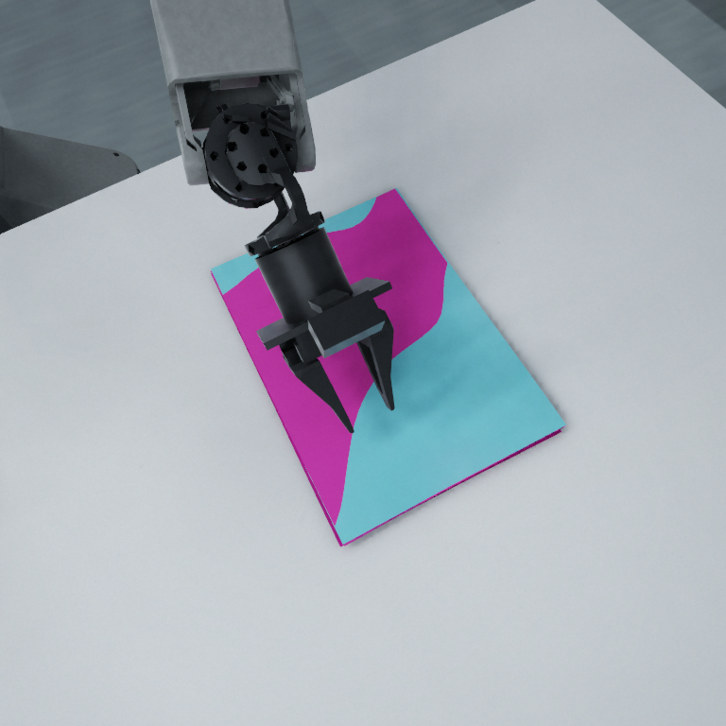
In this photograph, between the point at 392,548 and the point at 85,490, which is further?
the point at 85,490

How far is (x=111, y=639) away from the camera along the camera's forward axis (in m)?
0.467

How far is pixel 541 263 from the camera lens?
0.598 meters

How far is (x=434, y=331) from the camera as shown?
1.850 feet

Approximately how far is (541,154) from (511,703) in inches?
21.03

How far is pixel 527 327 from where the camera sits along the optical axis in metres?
0.568

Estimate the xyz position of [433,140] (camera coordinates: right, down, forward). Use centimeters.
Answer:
(7.9, -25.1, 67.3)

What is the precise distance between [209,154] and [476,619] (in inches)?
15.43

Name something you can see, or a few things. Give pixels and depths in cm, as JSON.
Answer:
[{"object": "light blue paper sheet", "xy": [489, 388], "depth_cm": 53.2}]

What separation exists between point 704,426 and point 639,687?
8.70 inches

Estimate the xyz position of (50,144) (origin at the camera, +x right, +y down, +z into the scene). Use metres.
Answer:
(-0.596, -0.417, 1.140)

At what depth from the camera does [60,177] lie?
111.3cm

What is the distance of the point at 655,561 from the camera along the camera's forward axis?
47.5cm

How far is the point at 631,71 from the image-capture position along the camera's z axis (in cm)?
70.6

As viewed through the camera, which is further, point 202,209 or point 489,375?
point 202,209

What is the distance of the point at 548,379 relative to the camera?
0.544 metres

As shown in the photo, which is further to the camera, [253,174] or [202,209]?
[202,209]

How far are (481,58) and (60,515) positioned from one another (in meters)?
0.678
